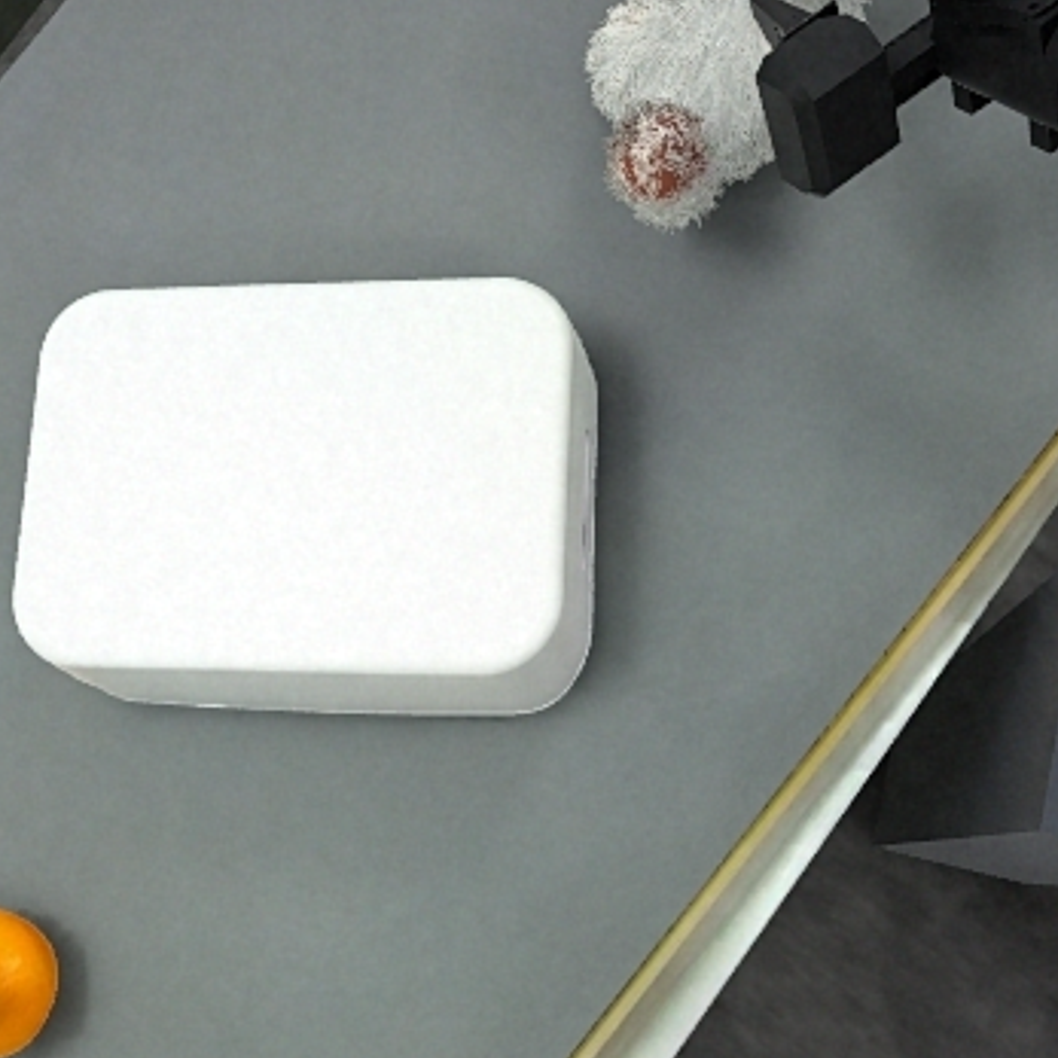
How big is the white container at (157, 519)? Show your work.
Real size ≈ 27.7 cm
Edges: (24, 495), (594, 495)
Size in the image = 594 − 24 = 570 px
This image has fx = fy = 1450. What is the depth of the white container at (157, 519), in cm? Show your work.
Depth = focal length × real size / size in the image = 1450 × 27.7 / 570 = 70.5 cm
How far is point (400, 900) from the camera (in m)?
0.726
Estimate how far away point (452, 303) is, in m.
0.689
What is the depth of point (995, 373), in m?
0.720
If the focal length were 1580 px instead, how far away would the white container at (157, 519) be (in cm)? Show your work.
Depth = focal length × real size / size in the image = 1580 × 27.7 / 570 = 76.8 cm
